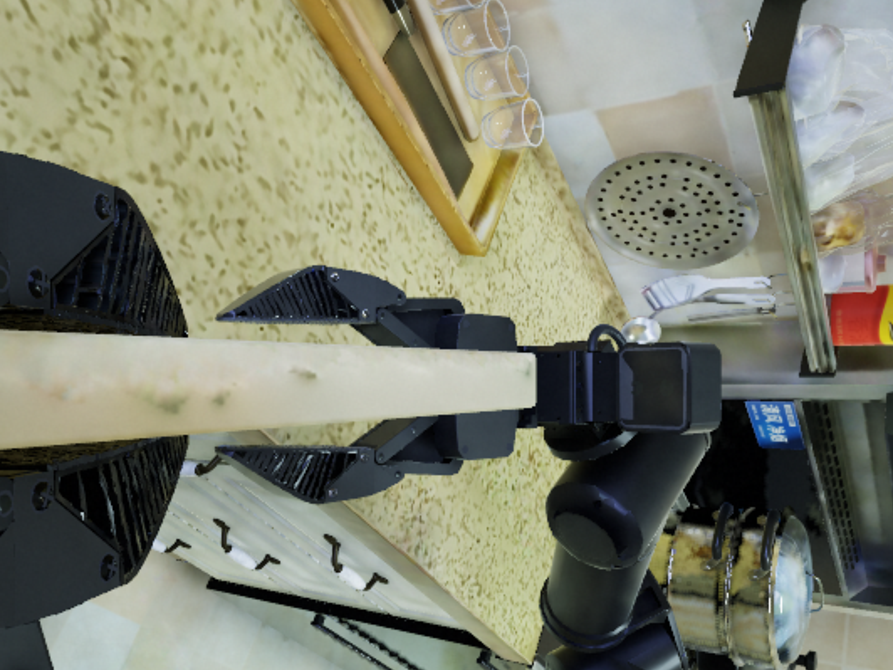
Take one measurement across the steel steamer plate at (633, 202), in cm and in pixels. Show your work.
Physical span ≈ 23.1 cm
Opposite edges: (586, 210), (758, 210)
Span in the image = 758 − 586 = 172 px
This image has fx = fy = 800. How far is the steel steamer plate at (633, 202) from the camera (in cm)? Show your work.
Distance from the camera = focal length × physical span ÷ span in the image = 800 × 23.1 ÷ 172 = 107.4 cm
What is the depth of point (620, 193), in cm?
109.8
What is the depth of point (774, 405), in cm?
125.0
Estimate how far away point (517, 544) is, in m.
1.09
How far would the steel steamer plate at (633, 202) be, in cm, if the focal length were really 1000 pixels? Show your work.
Distance from the camera = focal length × physical span ÷ span in the image = 1000 × 23.1 ÷ 172 = 134.3 cm
